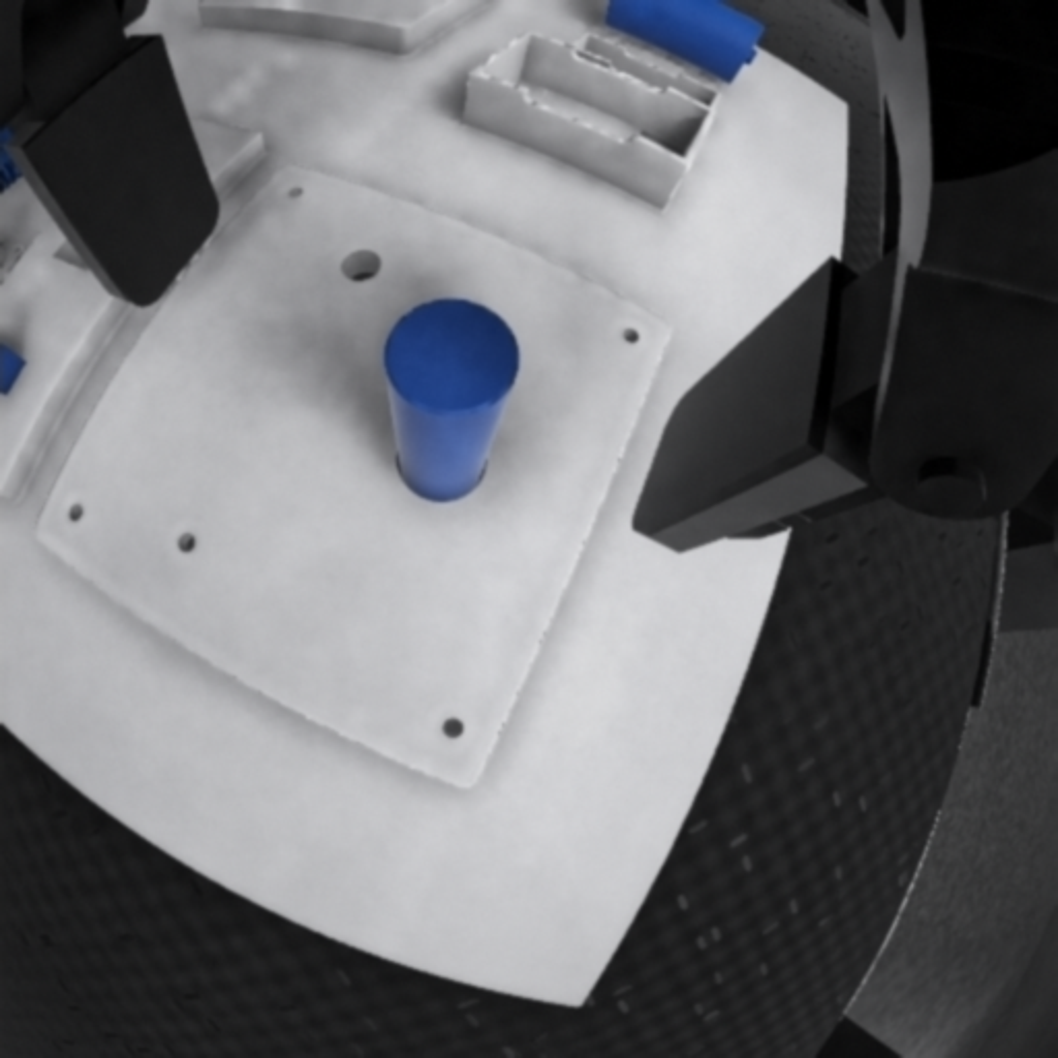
**What's the actual width across the blue cylinder at (447, 447)?**
Approximately 14 mm.

